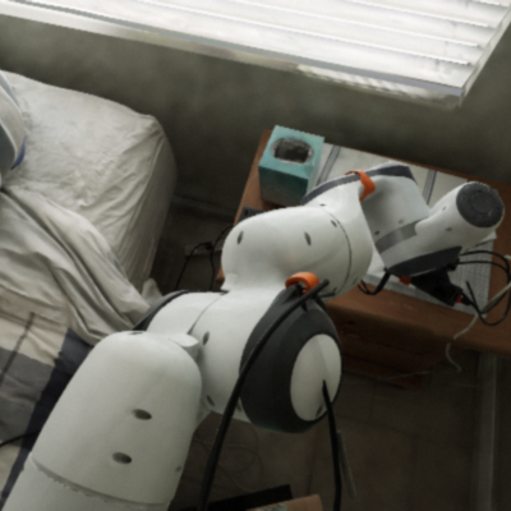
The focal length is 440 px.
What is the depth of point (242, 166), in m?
1.40
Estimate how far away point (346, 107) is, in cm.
106.9
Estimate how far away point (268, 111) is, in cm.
115.4
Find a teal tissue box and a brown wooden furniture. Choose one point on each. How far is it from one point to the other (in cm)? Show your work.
Teal tissue box: at (277, 178), depth ~ 92.2 cm
Brown wooden furniture: at (359, 346), depth ~ 125.9 cm
Gap across the image ~ 49.3 cm
Depth gap = 125.9 - 92.2 = 33.7 cm
Total distance = sqrt(gap across the image**2 + depth gap**2) = sqrt(49.3**2 + 33.7**2) = 59.7 cm
